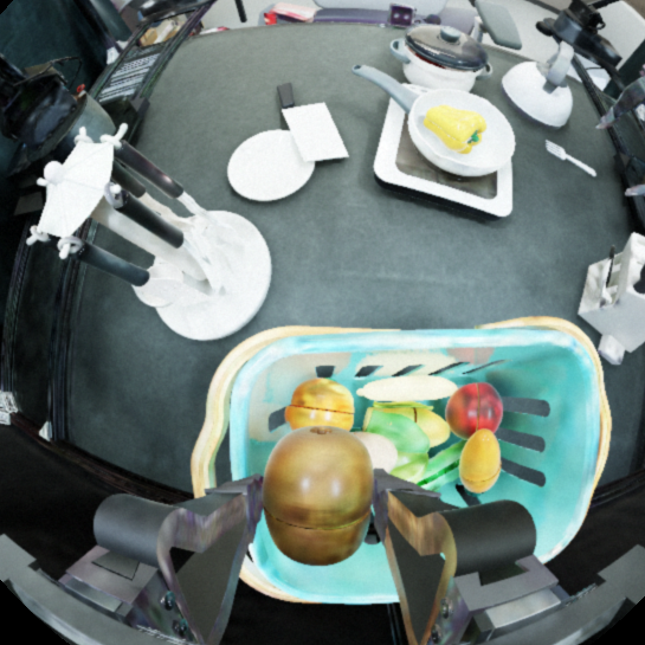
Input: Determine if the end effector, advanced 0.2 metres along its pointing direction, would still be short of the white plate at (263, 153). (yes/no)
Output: No
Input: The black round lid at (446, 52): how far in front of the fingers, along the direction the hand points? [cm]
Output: Approx. 9.5 centimetres
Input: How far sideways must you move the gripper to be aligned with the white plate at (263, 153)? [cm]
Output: Left 7.3 centimetres
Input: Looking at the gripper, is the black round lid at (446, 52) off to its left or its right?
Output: Right
